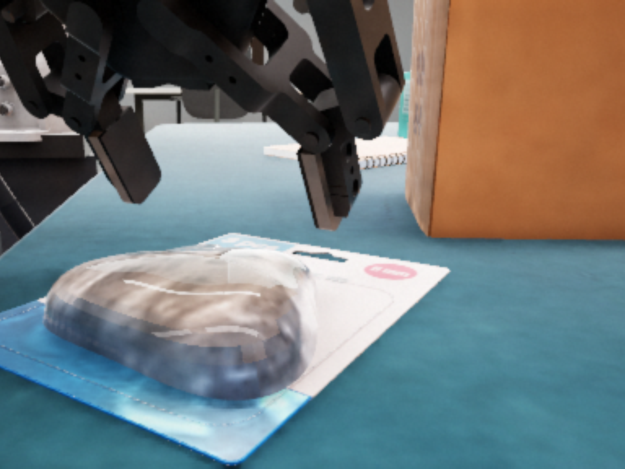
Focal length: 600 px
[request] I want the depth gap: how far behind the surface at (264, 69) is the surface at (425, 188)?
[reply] 16.4 cm
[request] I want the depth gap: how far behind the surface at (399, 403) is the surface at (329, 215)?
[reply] 5.0 cm
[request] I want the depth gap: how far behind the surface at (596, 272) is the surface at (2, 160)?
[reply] 38.7 cm
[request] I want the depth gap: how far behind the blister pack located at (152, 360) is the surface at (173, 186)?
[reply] 32.0 cm
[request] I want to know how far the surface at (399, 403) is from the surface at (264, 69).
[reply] 10.4 cm
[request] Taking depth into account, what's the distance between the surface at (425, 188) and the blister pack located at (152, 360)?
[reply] 21.7 cm
